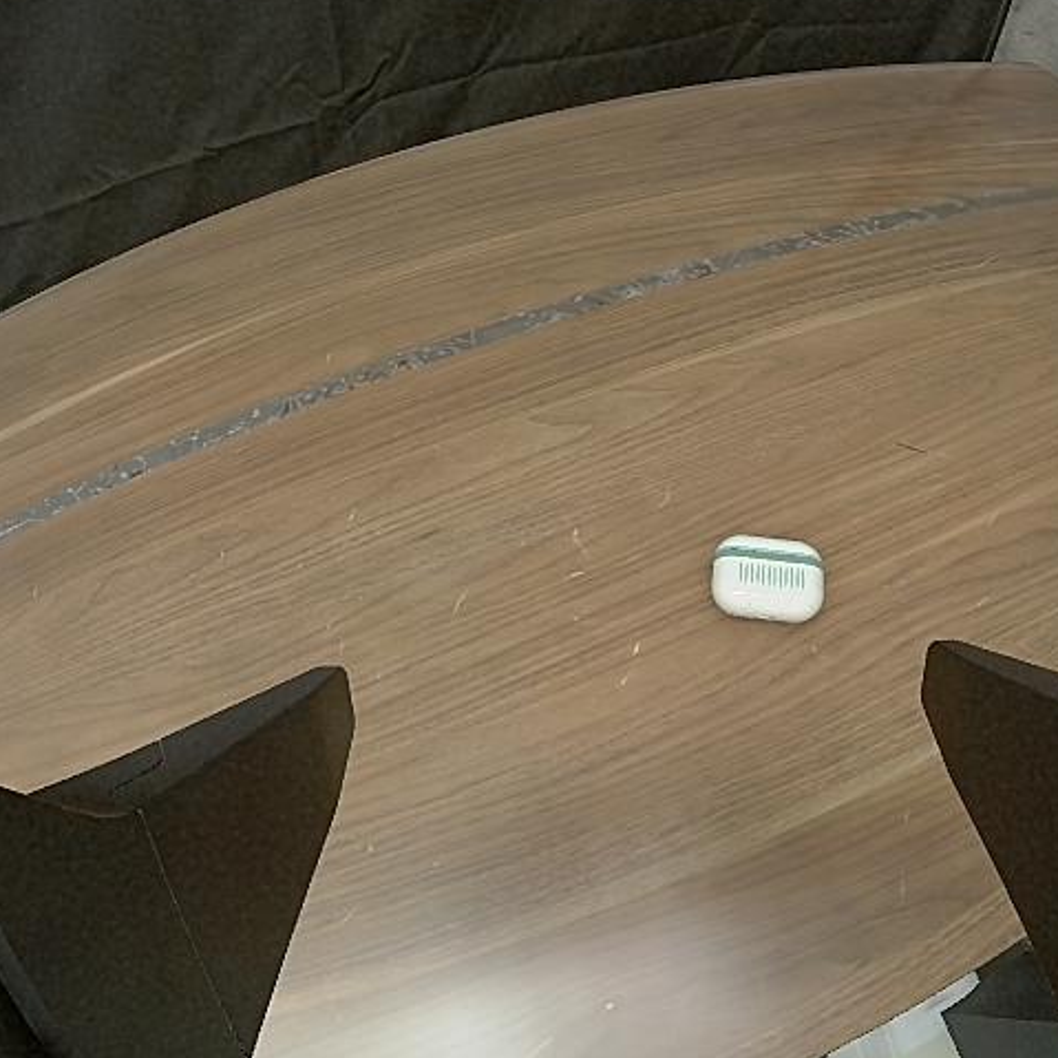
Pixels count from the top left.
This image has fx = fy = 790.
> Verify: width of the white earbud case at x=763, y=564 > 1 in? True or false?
true
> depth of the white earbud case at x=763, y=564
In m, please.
0.40
